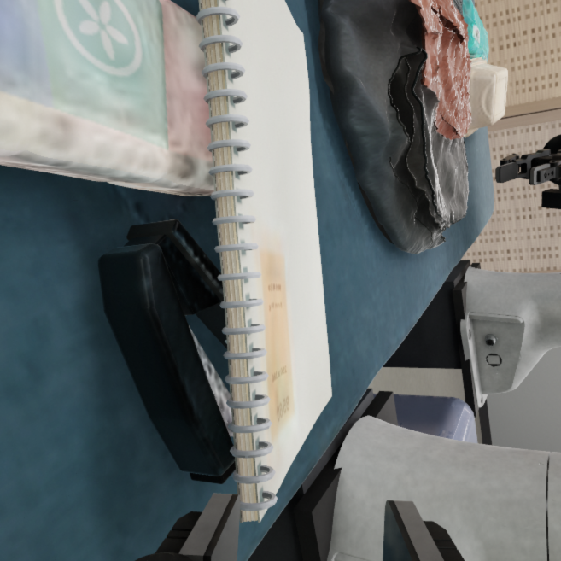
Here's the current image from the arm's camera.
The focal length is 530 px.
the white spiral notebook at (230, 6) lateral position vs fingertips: 1.3 in left.
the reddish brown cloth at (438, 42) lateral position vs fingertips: 4.3 in right.
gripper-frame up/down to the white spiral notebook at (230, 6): 7.0 in up.
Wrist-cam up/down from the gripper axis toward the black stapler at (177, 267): Up.
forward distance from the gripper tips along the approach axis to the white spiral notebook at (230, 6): 2.5 in.
